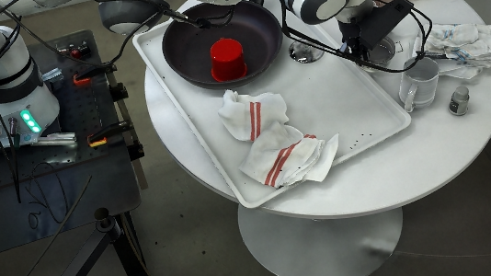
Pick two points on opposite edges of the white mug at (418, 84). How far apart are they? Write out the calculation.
Actual size ≈ 8.0 cm
Edges: (401, 81), (435, 88)
Size in pixels = √((435 − 401)² + (88 − 81)²) = 35 px
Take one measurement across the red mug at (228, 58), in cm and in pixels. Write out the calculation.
Actual size ≈ 7.9 cm
Edges: (211, 60), (243, 58)
Size in pixels = √((243 − 211)² + (60 − 58)²) = 32 px
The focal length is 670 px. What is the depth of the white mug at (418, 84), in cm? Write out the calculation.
Depth = focal length × actual size ÷ size in pixels = 670 × 8.0 ÷ 35 = 153.1 cm
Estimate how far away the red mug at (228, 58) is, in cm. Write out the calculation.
Depth = focal length × actual size ÷ size in pixels = 670 × 7.9 ÷ 32 = 165.4 cm
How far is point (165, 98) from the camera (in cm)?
170.0
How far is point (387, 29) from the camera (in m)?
1.399
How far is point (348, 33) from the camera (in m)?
1.468
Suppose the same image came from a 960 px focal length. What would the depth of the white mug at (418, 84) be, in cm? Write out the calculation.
Depth = focal length × actual size ÷ size in pixels = 960 × 8.0 ÷ 35 = 219.4 cm
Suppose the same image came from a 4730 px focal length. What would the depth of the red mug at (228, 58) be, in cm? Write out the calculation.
Depth = focal length × actual size ÷ size in pixels = 4730 × 7.9 ÷ 32 = 1167.7 cm
